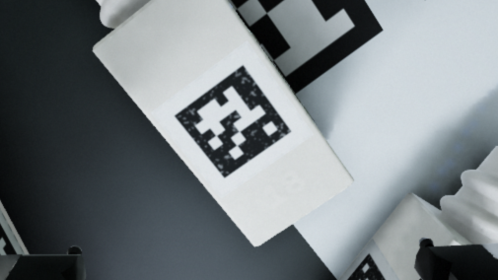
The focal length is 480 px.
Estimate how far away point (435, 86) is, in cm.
14.0
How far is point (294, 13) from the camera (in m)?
0.132
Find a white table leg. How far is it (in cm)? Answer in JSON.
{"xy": [204, 68], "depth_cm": 10.6}
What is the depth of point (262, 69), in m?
0.107
